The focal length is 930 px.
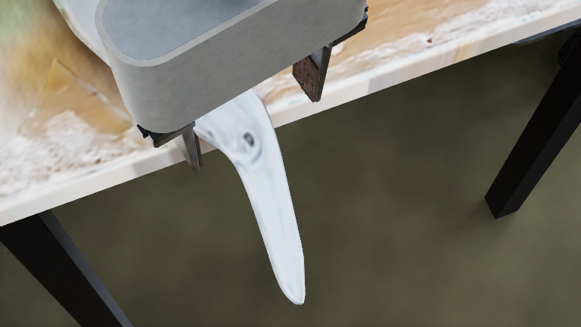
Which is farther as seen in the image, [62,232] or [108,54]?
[62,232]

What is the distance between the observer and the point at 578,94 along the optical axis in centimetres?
103.2

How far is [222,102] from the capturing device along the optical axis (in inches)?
20.04

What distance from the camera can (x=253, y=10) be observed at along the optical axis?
44.1 centimetres

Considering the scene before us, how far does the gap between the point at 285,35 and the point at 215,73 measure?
0.140 ft

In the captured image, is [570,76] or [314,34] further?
[570,76]

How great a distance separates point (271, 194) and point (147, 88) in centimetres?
23.3

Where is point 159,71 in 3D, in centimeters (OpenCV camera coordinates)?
(-6.1, -4.3, 43.5)

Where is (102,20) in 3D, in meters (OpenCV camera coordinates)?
(-0.088, -0.067, 0.437)

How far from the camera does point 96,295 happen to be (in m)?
1.011

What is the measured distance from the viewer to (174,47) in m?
0.433

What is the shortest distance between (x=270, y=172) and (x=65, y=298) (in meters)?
0.408

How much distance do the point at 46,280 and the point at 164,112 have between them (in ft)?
1.592

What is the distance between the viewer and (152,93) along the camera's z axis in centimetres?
45.6

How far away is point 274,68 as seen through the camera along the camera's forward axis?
511mm

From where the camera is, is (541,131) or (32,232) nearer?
(32,232)

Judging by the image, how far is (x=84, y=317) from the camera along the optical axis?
1068 millimetres

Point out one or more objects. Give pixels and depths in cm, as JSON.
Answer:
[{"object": "long grey motorcycle panel", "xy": [272, 201], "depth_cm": 67.1}]
